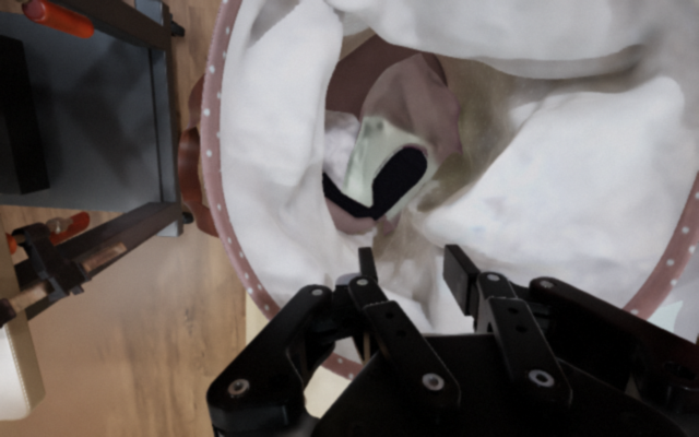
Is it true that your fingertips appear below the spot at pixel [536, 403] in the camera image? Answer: No.
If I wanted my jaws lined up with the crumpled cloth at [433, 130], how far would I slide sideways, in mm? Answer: Should be 103mm right.
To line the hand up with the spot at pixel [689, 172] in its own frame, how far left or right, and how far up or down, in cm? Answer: Go 22.6cm right and 4.0cm up.
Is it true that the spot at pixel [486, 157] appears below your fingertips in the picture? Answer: No.
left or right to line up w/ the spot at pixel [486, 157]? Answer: Right for the spot at pixel [486, 157].
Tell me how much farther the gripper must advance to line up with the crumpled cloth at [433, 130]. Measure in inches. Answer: 13.8in from the fingertips.
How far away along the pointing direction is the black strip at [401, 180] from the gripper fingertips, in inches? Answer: Close to 14.3in.
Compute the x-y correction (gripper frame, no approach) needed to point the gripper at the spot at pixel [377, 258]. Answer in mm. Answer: Go 18mm right and 154mm down.
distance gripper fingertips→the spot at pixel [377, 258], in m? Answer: It's 0.370m.
